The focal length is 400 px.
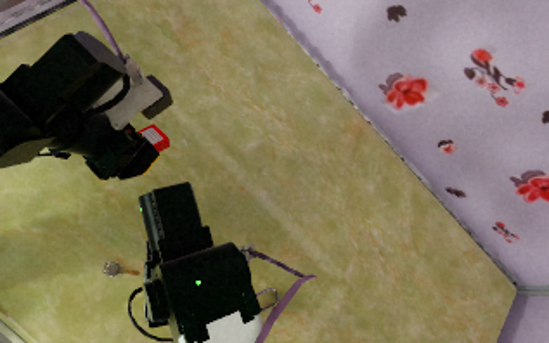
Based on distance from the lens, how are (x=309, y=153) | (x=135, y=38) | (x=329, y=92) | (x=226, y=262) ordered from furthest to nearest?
(x=329, y=92)
(x=309, y=153)
(x=135, y=38)
(x=226, y=262)

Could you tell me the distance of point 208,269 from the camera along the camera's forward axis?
348 millimetres

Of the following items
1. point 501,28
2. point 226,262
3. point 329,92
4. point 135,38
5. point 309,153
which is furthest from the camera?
point 329,92

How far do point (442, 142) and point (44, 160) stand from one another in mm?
747

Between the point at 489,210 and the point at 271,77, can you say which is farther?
the point at 489,210

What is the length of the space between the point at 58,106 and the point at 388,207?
0.669 metres

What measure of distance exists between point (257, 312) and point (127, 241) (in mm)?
390

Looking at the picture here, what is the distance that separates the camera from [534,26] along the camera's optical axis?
0.560m

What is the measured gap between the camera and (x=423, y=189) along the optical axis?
90.5 cm

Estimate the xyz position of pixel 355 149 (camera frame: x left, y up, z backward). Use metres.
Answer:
(-0.183, 0.049, -0.863)

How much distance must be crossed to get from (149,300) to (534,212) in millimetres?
797

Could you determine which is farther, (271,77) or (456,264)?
(456,264)

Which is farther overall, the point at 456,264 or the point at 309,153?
the point at 456,264

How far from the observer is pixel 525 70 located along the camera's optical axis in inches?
24.11

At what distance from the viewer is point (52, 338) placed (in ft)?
1.986

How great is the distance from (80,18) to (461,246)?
0.917 m

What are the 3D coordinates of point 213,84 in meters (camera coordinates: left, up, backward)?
(0.114, 0.172, -0.779)

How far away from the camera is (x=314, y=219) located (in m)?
0.789

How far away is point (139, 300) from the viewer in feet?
2.142

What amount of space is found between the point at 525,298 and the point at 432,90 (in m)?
0.608

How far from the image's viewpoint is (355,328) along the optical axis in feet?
2.519

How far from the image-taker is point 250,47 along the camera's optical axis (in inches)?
32.54

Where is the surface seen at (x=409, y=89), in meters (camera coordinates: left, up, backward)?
(-0.285, 0.173, -0.798)
